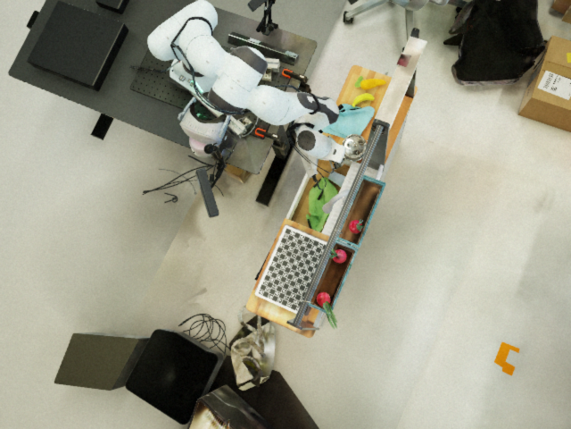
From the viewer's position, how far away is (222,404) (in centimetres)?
231.6

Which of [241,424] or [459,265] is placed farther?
[459,265]

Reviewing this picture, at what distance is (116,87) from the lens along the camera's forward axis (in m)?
2.243

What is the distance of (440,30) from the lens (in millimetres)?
2877

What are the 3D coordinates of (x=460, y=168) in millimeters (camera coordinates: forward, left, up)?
(2721, -887, 232)

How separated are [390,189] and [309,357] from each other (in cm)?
93.2

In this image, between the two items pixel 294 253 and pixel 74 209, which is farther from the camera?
pixel 74 209

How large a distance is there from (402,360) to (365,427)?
359 mm

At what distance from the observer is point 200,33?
1.647 meters

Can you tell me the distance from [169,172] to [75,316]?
0.900m

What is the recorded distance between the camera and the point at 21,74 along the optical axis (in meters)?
2.306

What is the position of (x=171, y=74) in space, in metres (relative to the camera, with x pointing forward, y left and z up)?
(2.137, 0.452, 0.555)

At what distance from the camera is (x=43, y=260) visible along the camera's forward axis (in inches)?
113.53

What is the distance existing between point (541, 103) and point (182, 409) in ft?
7.252

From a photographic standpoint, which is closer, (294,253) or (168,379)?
(294,253)

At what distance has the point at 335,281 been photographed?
2.012m

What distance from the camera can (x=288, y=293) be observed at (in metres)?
2.089
